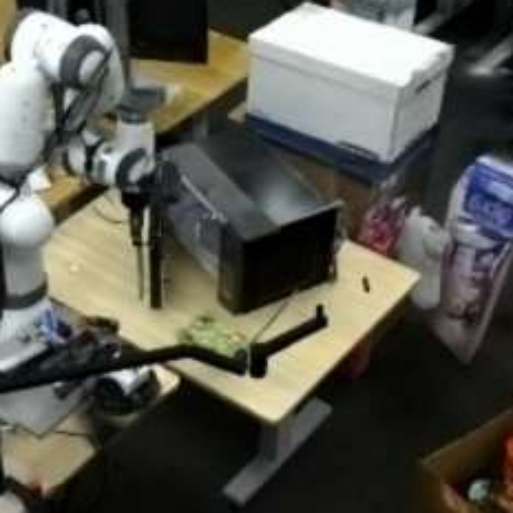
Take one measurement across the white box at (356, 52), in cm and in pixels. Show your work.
Actual size ≈ 51.7 cm
Endpoints: (265, 25), (433, 75)
Size in the image = √((433 - 265)² + (75 - 25)²) = 175 px
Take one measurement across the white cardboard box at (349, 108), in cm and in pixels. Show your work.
Actual size ≈ 56.8 cm
Endpoints: (245, 103), (437, 114)
Size in the image = √((437 - 245)² + (114 - 103)²) = 192 px
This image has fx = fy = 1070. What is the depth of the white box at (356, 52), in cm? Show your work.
Distance = focal length · actual size / size in the image = 1070 · 51.7 / 175 = 316.1 cm
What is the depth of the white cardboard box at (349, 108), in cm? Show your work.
Distance = focal length · actual size / size in the image = 1070 · 56.8 / 192 = 316.5 cm
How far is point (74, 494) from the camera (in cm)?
318.8
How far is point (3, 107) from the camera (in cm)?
200.3
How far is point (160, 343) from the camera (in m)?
2.69
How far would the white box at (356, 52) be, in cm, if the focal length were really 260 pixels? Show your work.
Distance = focal length · actual size / size in the image = 260 · 51.7 / 175 = 76.8 cm
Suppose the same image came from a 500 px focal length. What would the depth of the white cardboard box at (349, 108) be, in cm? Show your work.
Distance = focal length · actual size / size in the image = 500 · 56.8 / 192 = 147.9 cm
